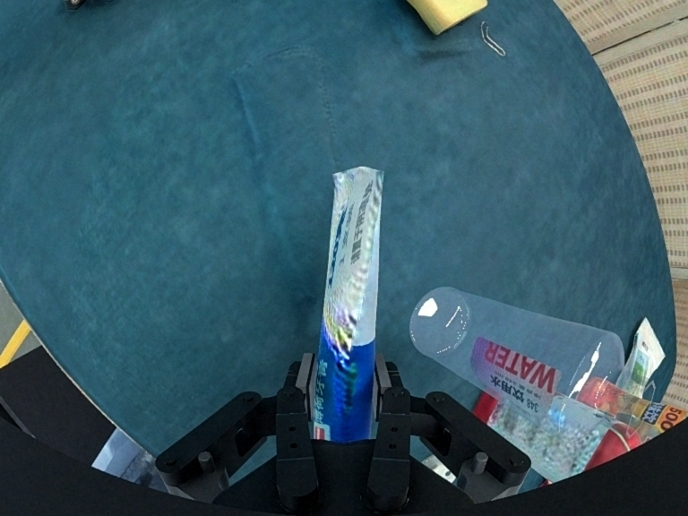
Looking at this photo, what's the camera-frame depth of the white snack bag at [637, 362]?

Around 31.3 centimetres.

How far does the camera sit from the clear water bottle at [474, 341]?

Around 16.1 centimetres.

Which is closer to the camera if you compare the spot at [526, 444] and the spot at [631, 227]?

The spot at [526, 444].

